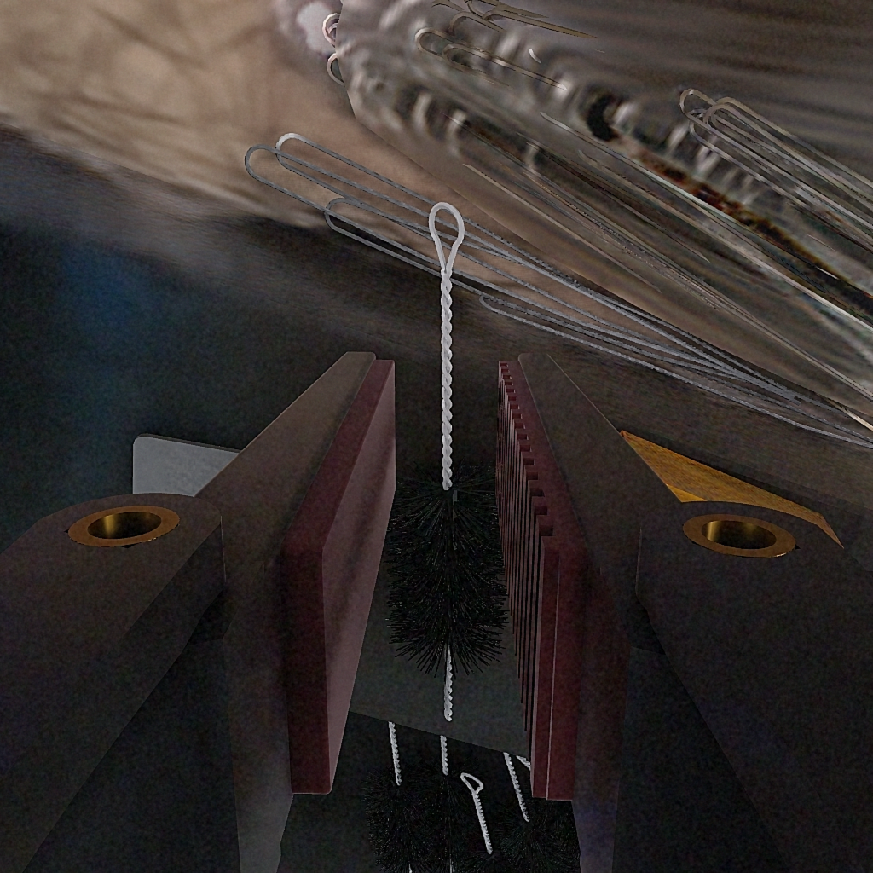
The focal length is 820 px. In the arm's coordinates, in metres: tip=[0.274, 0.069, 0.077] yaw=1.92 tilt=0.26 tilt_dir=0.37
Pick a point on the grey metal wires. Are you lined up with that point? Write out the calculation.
Grey metal wires: pixel (482, 262)
Going straight down, the gripper lands at: (447, 365)
Offset right in the picture ≈ 0.008 m
Offset up in the picture ≈ 0.000 m
Picture right, in the arm's axes = (cos(yaw), sin(yaw)) = (cos(1.92), sin(1.92)) = (-0.342, 0.940)
Picture up, in the arm's axes = (-sin(yaw), cos(yaw)) = (-0.940, -0.342)
Move = offset right * picture right + offset up * picture up = 0.008 * (-0.342, 0.940) + 0.000 * (-0.940, -0.342) = (-0.003, 0.008) m
Target = tip + move = (0.274, 0.069) + (-0.003, 0.008) = (0.271, 0.077) m
Distance to move = sqrt((-0.003)^2 + 0.008^2) = 0.009 m
Lined up (within 0.02 m)? 0.009 < 0.02, so yes
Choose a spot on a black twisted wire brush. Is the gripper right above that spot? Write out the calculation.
Black twisted wire brush: pixel (445, 535)
Going straight down, the gripper lands at: (447, 365)
Offset right in the picture ≈ 0.001 m
Offset up in the picture ≈ -0.036 m
Picture right, in the arm's axes = (cos(yaw), sin(yaw)) = (cos(1.92), sin(1.92)) = (-0.342, 0.940)
Picture up, in the arm's axes = (-sin(yaw), cos(yaw)) = (-0.940, -0.342)
Move = offset right * picture right + offset up * picture up = 0.001 * (-0.342, 0.940) + (-0.036) * (-0.940, -0.342) = (0.033, 0.013) m
Target = tip + move = (0.274, 0.069) + (0.033, 0.013) = (0.307, 0.082) m
Distance to move = sqrt(0.033^2 + 0.013^2) = 0.035 m
Lined up (within 0.02 m)? 0.035 >= 0.02, so no
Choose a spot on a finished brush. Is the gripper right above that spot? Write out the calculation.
Finished brush: pixel (399, 847)
Going straight down, the gripper lands at: (447, 365)
Offset right in the picture ≈ -0.015 m
Offset up in the picture ≈ -0.205 m
Picture right, in the arm's axes = (cos(yaw), sin(yaw)) = (cos(1.92), sin(1.92)) = (-0.342, 0.940)
Picture up, in the arm's axes = (-sin(yaw), cos(yaw)) = (-0.940, -0.342)
Move = offset right * picture right + offset up * picture up = -0.015 * (-0.342, 0.940) + (-0.205) * (-0.940, -0.342) = (0.198, 0.056) m
Target = tip + move = (0.274, 0.069) + (0.198, 0.056) = (0.472, 0.125) m
Distance to move = sqrt(0.198^2 + 0.056^2) = 0.206 m
Lined up (within 0.02 m)? 0.206 >= 0.02, so no
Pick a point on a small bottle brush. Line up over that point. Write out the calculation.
Small bottle brush: pixel (564, 814)
Going straight down, the gripper lands at: (447, 365)
Offset right in the picture ≈ 0.039 m
Offset up in the picture ≈ -0.181 m
Picture right, in the arm's axes = (cos(yaw), sin(yaw)) = (cos(1.92), sin(1.92)) = (-0.342, 0.940)
Picture up, in the arm's axes = (-sin(yaw), cos(yaw)) = (-0.940, -0.342)
Move = offset right * picture right + offset up * picture up = 0.039 * (-0.342, 0.940) + (-0.181) * (-0.940, -0.342) = (0.157, 0.099) m
Target = tip + move = (0.274, 0.069) + (0.157, 0.099) = (0.431, 0.168) m
Distance to move = sqrt(0.157^2 + 0.099^2) = 0.186 m
Lined up to begin with (within 0.02 m)? 0.186 >= 0.02, so no
